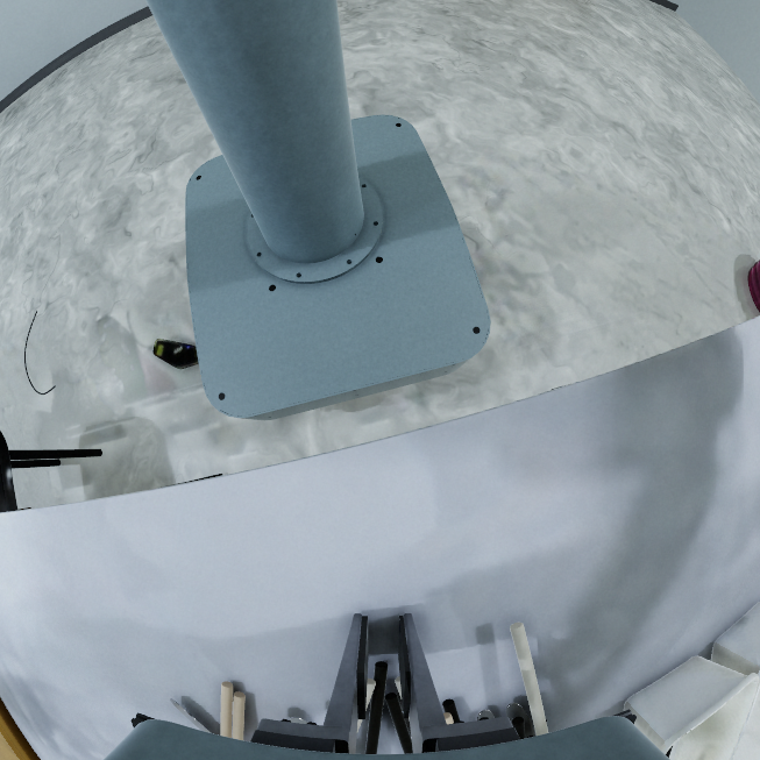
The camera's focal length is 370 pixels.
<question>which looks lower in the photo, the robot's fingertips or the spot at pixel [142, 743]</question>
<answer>The spot at pixel [142, 743]</answer>
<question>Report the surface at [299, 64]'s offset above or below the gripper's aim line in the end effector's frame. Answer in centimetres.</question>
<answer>Up 41.1 centimetres</answer>
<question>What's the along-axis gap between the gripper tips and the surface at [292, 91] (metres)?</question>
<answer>0.045 metres</answer>
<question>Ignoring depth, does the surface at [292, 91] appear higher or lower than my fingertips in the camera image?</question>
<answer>Higher</answer>
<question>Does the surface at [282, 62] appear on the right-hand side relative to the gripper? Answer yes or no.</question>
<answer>No</answer>
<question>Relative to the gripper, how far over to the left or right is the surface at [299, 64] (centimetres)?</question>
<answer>Left 7.1 centimetres</answer>
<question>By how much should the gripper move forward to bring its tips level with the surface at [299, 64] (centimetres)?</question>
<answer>1.8 centimetres</answer>
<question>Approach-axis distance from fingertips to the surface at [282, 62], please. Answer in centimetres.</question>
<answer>0.8 centimetres</answer>
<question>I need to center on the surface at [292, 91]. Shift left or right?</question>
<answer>Left</answer>
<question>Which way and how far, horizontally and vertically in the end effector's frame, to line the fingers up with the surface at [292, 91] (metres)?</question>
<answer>Left 0.080 metres and up 0.403 metres</answer>
